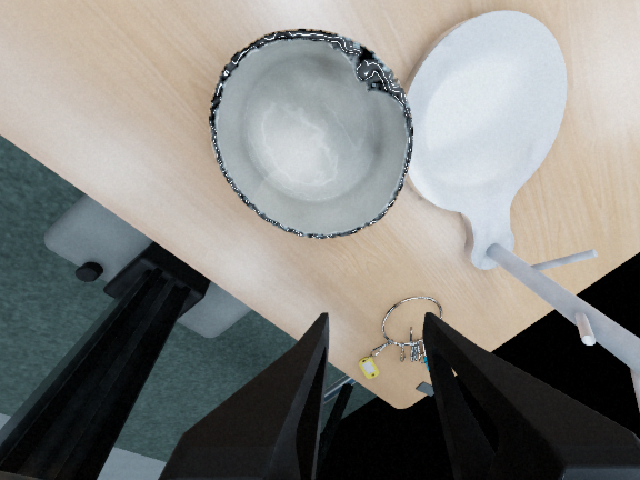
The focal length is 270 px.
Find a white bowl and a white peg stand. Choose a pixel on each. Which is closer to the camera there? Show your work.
White bowl: at (305, 96), depth ≈ 21.2 cm
White peg stand: at (487, 88), depth ≈ 23.8 cm
Compare the depths: 21.2 < 23.8
Closer to the camera: white bowl
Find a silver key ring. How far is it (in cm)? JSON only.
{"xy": [369, 370], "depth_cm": 39.7}
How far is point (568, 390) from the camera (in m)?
1.03
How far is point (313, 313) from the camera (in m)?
0.33
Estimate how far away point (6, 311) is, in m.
0.84
